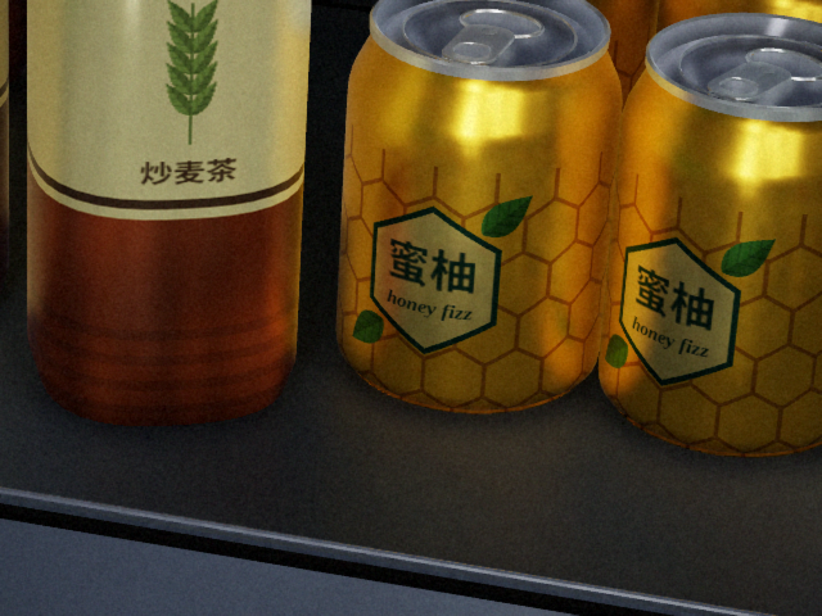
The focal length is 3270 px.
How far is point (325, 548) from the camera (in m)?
0.73
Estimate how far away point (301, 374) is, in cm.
79.8
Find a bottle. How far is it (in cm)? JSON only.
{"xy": [153, 250], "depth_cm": 74.7}
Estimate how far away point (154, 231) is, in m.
0.74
